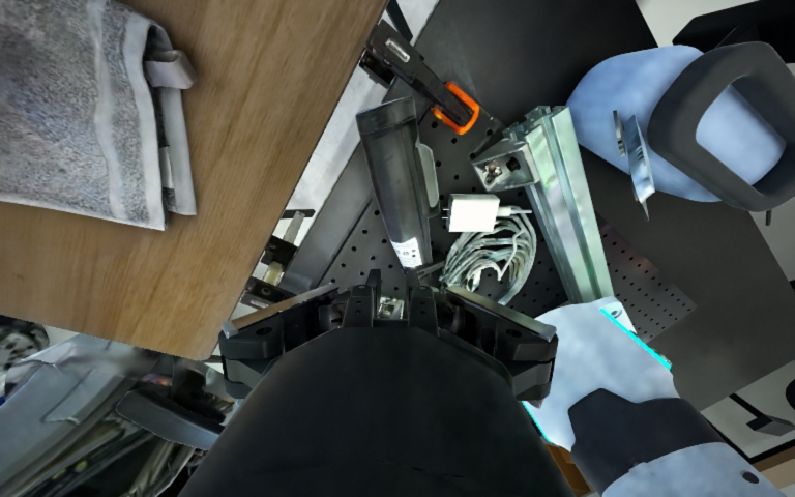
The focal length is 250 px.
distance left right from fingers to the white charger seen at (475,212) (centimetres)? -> Right by 8.4 centimeters
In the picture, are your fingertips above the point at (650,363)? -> Yes
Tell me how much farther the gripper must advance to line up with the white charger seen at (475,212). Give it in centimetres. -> 7.9 centimeters
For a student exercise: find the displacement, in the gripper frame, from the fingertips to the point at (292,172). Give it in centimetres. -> Left by 10.2 centimeters, up by 8.8 centimeters, forward by 8.0 centimeters
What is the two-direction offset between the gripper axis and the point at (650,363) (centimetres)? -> Right by 24.7 centimeters, down by 9.3 centimeters
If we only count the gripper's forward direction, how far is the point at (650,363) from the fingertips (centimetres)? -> 3.1 centimeters
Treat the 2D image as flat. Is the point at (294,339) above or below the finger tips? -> Below
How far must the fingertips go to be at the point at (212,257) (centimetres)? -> 22.7 centimeters
